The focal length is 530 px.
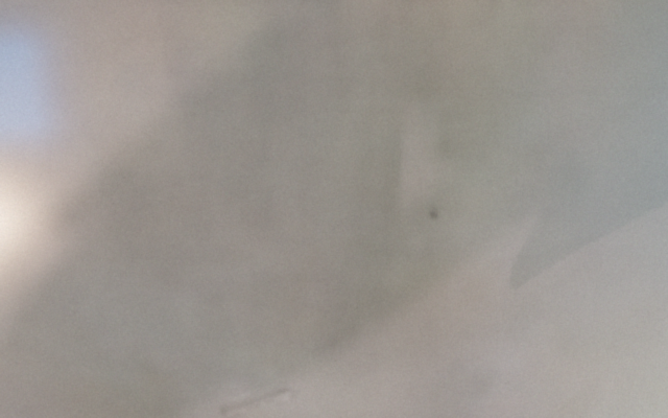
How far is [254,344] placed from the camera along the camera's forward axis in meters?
0.204

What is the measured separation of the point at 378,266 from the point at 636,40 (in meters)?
0.118

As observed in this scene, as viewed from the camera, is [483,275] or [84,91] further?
[483,275]

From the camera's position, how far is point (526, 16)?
0.553ft

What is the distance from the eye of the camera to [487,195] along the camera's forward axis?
0.632ft

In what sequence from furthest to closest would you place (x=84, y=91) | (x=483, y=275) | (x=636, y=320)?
(x=636, y=320)
(x=483, y=275)
(x=84, y=91)

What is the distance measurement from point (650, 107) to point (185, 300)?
18.1 cm

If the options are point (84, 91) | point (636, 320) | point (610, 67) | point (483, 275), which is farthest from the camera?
point (636, 320)

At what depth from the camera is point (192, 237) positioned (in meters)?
0.183

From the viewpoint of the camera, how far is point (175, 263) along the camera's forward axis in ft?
0.611

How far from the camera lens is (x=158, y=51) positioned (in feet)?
0.518

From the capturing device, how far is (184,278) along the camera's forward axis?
0.620ft

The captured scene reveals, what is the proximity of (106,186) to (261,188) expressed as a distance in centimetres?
5.0

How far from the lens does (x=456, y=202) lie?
192mm

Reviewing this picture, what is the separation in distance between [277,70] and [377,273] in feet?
0.273

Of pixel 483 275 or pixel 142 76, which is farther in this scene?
pixel 483 275

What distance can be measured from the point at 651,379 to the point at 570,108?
0.143m

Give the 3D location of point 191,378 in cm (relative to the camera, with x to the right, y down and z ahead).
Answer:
(-5.6, 6.7, 20.7)

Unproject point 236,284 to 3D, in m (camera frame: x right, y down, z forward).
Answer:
(-0.036, 0.028, 0.193)

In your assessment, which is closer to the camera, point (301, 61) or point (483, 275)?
point (301, 61)

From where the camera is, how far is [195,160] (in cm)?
17.2

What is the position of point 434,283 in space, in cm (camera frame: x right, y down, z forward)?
(3.9, 2.9, 20.5)
